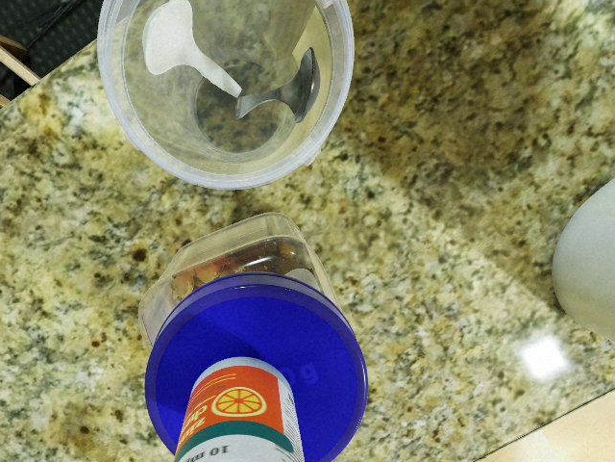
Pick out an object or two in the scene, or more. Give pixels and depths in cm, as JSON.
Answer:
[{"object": "bottle", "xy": [251, 425], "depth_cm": 15.1}, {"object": "metal spoon", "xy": [304, 88], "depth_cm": 24.7}]

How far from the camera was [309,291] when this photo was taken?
9.00 inches

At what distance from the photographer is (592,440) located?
557 millimetres

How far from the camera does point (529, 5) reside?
0.386 meters

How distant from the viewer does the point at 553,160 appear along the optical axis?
407 mm

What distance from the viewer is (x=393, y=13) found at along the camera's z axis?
0.373m

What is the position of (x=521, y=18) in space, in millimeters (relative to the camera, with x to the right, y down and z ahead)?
(157, -157, 386)

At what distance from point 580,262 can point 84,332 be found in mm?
413

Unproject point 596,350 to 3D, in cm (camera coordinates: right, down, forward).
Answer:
(25.6, 11.2, 44.0)

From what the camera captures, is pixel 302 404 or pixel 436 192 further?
pixel 436 192

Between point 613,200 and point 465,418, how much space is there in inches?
8.69

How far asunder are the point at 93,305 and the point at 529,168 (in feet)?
1.259

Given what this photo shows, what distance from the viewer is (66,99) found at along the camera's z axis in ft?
1.143

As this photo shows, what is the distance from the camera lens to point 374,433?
427 mm

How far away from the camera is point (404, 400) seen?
42.5 cm

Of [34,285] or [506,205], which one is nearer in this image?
[34,285]
